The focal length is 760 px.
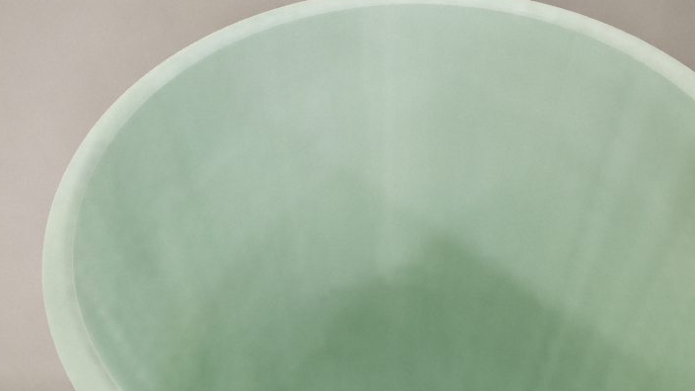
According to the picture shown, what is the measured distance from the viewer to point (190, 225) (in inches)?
4.87

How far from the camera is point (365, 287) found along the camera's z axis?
16.5 centimetres

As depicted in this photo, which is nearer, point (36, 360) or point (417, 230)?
point (417, 230)

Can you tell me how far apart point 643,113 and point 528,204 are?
3.3 centimetres

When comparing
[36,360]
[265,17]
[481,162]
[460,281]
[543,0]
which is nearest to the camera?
[265,17]

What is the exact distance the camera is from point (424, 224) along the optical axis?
153mm

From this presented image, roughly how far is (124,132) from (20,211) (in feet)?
0.49

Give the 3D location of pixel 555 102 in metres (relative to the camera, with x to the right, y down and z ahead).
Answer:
(0.034, -0.015, 0.123)

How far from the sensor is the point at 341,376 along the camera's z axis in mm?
183

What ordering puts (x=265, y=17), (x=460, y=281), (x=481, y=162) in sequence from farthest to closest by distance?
(x=460, y=281)
(x=481, y=162)
(x=265, y=17)

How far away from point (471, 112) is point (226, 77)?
0.04 metres

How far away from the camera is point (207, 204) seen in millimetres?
126

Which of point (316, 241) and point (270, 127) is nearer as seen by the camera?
point (270, 127)

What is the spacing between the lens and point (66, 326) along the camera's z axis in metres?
0.08

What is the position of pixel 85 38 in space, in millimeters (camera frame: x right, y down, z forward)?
(-68, -41, 196)

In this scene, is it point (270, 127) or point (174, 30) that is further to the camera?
point (174, 30)

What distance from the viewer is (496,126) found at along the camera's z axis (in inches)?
5.20

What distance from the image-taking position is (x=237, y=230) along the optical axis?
135 mm

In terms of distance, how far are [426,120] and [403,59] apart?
1.3cm

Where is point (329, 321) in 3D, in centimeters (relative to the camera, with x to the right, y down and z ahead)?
(-0.4, 2.8, 16.8)

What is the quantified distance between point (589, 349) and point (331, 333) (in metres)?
0.06

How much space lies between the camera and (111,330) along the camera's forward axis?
3.72 inches

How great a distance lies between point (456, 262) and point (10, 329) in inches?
7.23
